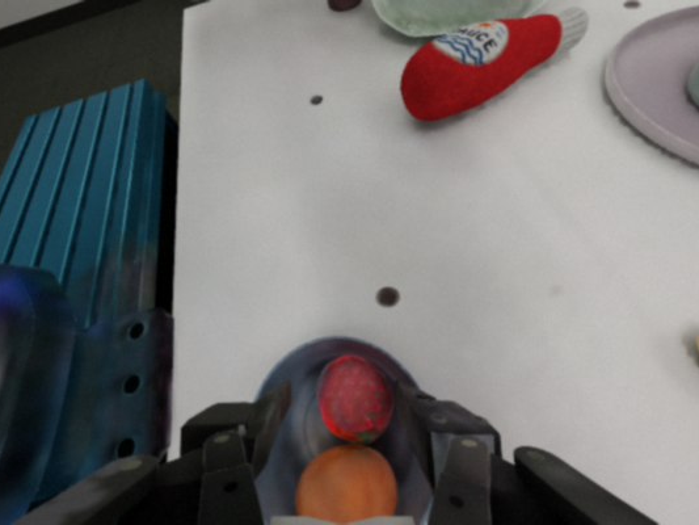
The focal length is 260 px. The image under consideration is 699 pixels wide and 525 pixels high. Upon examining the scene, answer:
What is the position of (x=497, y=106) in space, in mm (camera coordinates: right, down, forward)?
(176, -187, 318)

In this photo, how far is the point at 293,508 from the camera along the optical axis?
0.158 meters

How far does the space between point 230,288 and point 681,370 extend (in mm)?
362

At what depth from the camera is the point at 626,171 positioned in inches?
10.26

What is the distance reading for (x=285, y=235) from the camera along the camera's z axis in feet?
0.910

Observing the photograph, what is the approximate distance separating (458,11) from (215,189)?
381 millimetres

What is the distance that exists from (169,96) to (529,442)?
6.784 ft

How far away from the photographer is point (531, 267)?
232 millimetres

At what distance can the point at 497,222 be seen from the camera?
25.4 cm

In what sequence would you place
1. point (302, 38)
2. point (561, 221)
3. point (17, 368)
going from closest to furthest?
point (17, 368)
point (561, 221)
point (302, 38)

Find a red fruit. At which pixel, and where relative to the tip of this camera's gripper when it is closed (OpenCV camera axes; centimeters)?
(367, 394), offset (1.6, 0.2, -0.1)

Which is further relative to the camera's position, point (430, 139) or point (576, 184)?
point (430, 139)

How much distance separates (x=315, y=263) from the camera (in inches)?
10.20

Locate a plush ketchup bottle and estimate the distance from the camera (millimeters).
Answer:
[454, 57], 251 millimeters

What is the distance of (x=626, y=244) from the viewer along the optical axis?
0.756ft

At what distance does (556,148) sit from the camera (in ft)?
0.924

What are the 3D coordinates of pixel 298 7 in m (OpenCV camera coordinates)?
(-0.100, -0.487, 0.494)

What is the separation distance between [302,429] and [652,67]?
1.728 ft

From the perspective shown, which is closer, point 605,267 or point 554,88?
point 605,267
